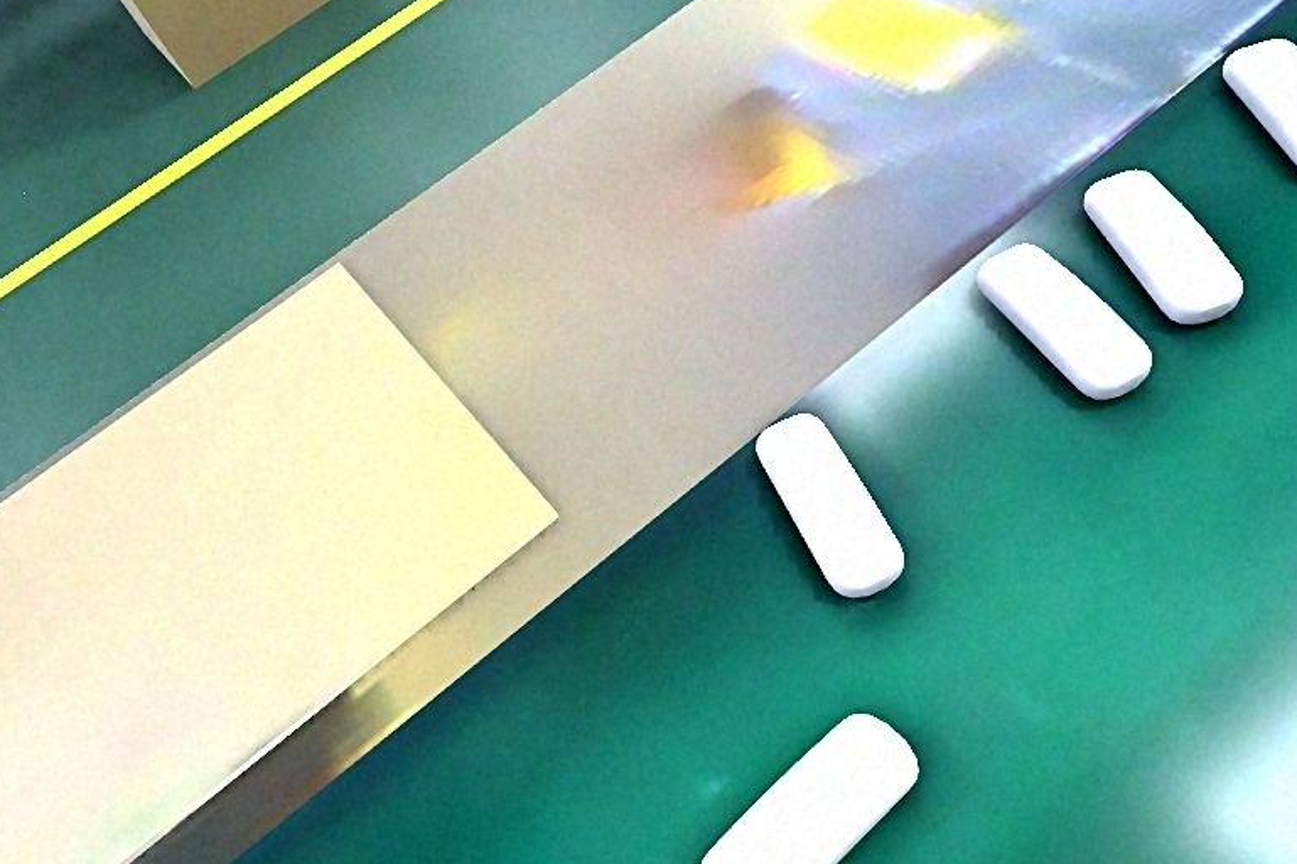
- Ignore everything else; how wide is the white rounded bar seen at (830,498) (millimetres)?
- 36 mm
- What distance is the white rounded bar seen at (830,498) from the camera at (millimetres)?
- 464 mm
